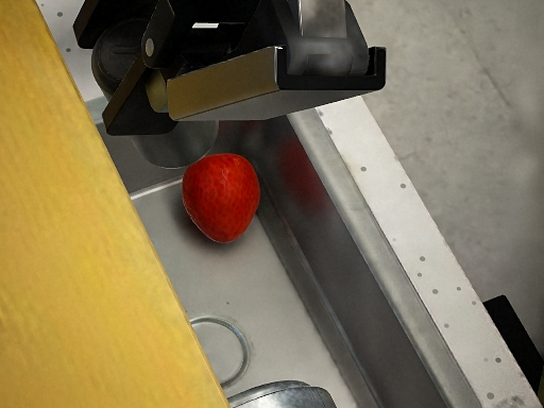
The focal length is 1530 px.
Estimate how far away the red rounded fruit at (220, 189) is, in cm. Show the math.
Real span ≈ 4.7 cm
Endpoints: (214, 154), (229, 242)
Span in the image = sqrt((229 - 214)^2 + (242 - 154)^2) = 89 px
Distance from the camera = focal length * real span / span in the image = 1530 * 4.7 / 89 = 80.8 cm
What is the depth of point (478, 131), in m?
1.463
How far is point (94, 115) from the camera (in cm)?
77.9
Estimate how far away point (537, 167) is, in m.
1.447
